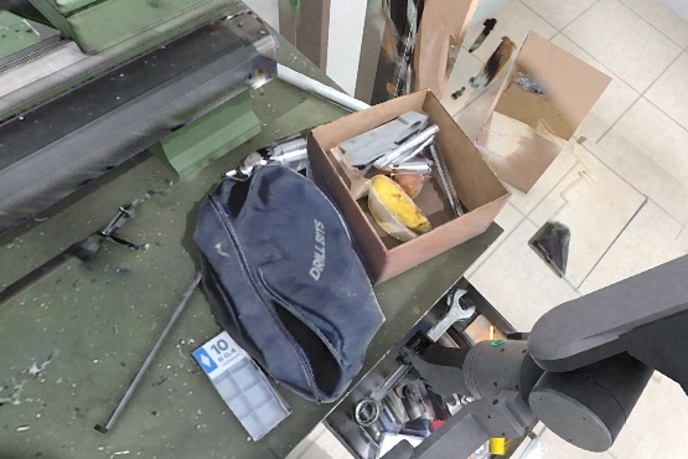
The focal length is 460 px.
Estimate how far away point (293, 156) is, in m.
0.479
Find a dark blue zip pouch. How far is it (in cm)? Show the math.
Location: (273, 269)
Edge pixels: (216, 317), (356, 254)
Apparent size = sqrt((356 - 216)**2 + (317 - 254)**2) = 154 px
Actual size ~ 14.1 cm
Depth = focal length * actual size / apparent size = 460 * 14.1 / 154 = 42.1 cm
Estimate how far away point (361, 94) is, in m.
0.996
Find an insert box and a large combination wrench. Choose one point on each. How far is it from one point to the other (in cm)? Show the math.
Insert box: at (249, 406), depth ~ 40.0 cm
Large combination wrench: at (378, 396), depth ~ 52.8 cm
Difference across the image ~ 11.1 cm
Depth difference = 52.8 - 40.0 = 12.8 cm
Straight-line distance = sqrt(difference across the image**2 + depth difference**2) = sqrt(11.1**2 + 12.8**2) = 16.9 cm
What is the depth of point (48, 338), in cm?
40.1
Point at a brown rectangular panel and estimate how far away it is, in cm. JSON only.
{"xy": [531, 132], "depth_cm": 135.7}
